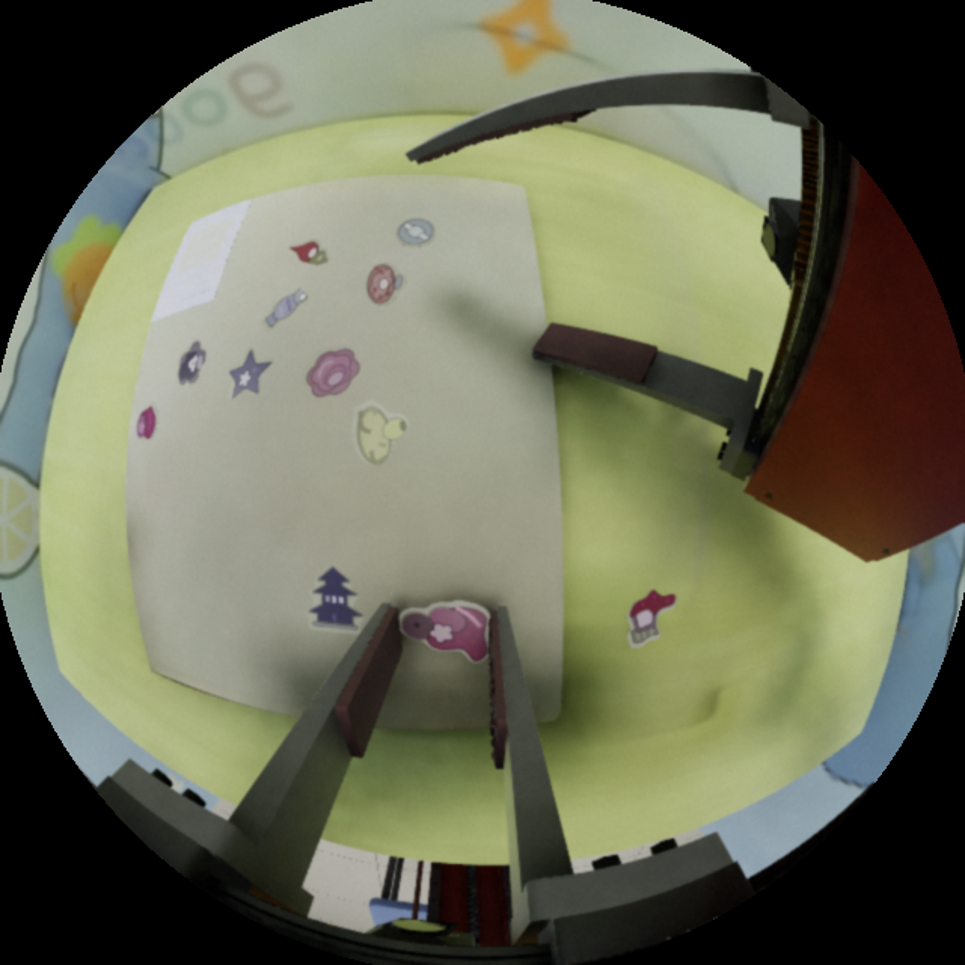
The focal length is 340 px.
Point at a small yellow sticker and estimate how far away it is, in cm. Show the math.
Position in the image: (367, 421)
Edges: (358, 453), (385, 410)
Size in the image = sqrt((385 - 358)^2 + (453 - 410)^2) = 51 px
True size: about 2.2 cm
Distance = focal length * true size / size in the image = 340 * 2.2 / 51 = 14.7 cm
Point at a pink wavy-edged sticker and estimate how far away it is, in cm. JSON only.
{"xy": [333, 361], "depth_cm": 13.9}
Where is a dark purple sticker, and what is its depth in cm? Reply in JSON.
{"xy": [338, 593], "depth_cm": 13.4}
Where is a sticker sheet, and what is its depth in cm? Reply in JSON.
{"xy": [257, 460], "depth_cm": 13.2}
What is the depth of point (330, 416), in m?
0.137
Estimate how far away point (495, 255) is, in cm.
15.5
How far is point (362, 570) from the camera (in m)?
0.136
